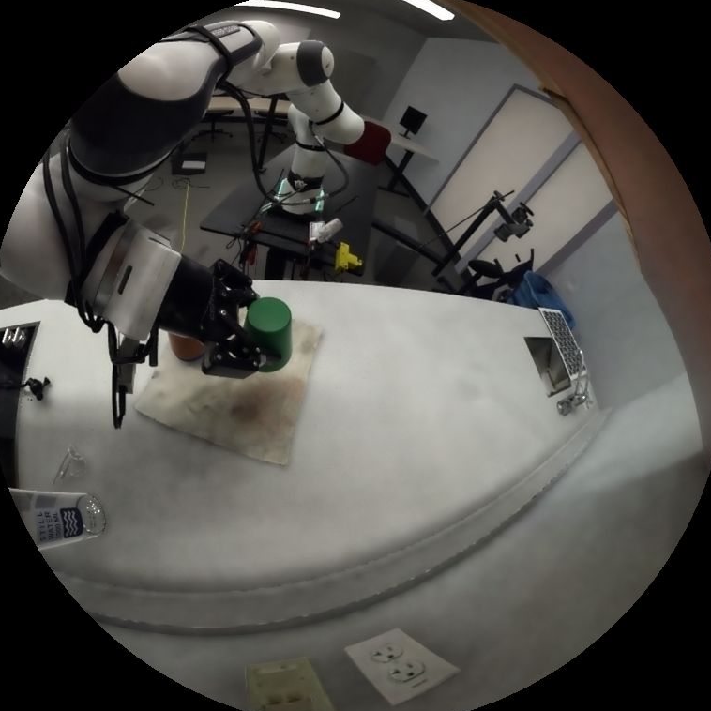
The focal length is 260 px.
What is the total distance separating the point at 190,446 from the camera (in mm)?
343

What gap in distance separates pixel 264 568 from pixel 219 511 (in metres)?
0.119

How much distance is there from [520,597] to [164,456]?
53.9 centimetres

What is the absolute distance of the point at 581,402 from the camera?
736mm

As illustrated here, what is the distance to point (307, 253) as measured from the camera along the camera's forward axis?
0.781m

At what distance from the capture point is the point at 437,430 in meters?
0.527

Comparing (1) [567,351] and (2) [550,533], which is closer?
(2) [550,533]

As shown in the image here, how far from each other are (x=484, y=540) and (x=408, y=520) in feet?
0.503

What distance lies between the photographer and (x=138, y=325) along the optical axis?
12.0 cm

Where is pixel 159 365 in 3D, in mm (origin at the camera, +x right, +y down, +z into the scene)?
(-355, 18, 371)

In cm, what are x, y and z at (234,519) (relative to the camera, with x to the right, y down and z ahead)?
(-19.2, 26.0, 31.8)

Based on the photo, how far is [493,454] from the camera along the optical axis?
55.2 cm

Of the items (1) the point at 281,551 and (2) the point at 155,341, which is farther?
(1) the point at 281,551

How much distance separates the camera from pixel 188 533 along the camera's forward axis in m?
0.276

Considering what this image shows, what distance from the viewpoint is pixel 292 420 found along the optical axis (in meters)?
0.426

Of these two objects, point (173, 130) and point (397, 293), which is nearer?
point (173, 130)

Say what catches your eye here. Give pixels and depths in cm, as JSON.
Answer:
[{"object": "patterned board", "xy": [566, 338], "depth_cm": 103.8}, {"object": "black chair", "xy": [488, 271], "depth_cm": 177.2}]

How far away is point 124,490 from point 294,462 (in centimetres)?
31.5
